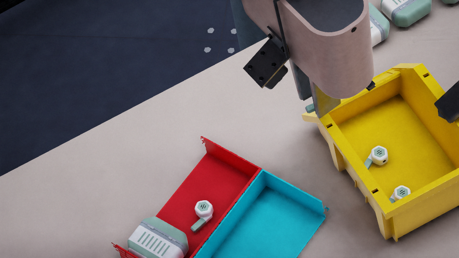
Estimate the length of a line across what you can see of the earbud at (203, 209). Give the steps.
Real size ≈ 2.8 cm
Edge pixels: (200, 228), (206, 200)
Size in the image = sqrt((206 - 200)^2 + (228 - 200)^2) = 29 px
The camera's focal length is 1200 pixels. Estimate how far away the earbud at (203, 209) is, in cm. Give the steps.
Distance = focal length * real size / size in the image = 1200 * 2.8 / 29 = 115.9 cm
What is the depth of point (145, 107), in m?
1.266
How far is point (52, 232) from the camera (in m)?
1.198
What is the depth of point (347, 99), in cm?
118.7
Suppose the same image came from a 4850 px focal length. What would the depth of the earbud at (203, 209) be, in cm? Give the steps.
Distance = focal length * real size / size in the image = 4850 * 2.8 / 29 = 468.3 cm
